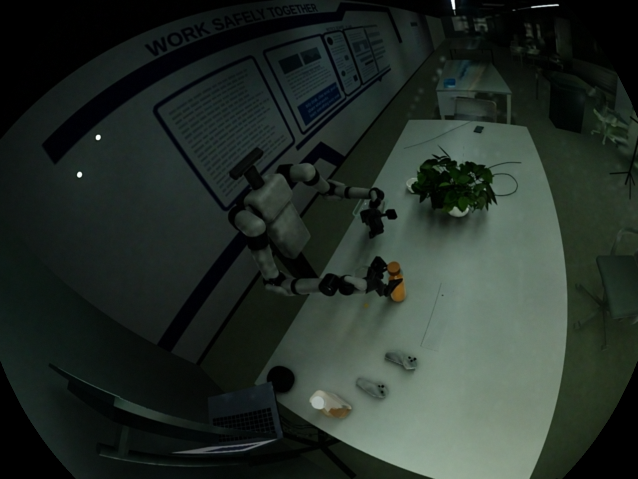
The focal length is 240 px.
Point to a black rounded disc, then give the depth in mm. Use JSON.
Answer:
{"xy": [282, 375], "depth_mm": 869}

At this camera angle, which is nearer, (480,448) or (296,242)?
(480,448)

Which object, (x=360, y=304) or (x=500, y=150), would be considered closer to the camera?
(x=360, y=304)

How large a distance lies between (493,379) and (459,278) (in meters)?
0.461

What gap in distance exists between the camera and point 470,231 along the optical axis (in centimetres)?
101.4

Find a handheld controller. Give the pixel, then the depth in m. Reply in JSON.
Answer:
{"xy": [411, 363], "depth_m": 0.710}

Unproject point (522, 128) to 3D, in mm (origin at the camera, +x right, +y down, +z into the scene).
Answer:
(1811, -989, 1371)

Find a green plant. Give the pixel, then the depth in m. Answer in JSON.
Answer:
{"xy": [430, 181], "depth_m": 1.037}

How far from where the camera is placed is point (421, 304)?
0.893 meters

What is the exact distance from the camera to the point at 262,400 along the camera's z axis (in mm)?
718

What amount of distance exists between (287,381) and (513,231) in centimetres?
127.5

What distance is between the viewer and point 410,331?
0.836m

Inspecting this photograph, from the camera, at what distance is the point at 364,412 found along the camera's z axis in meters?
0.684

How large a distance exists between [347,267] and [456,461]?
1.000 m

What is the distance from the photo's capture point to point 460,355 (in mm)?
688

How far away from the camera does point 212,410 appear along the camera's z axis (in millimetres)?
732

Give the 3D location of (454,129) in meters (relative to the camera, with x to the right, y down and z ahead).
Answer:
(1.194, -0.970, 1.679)

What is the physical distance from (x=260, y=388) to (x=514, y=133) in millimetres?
2469

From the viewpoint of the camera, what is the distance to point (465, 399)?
0.572 meters

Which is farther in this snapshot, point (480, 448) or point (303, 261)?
point (303, 261)
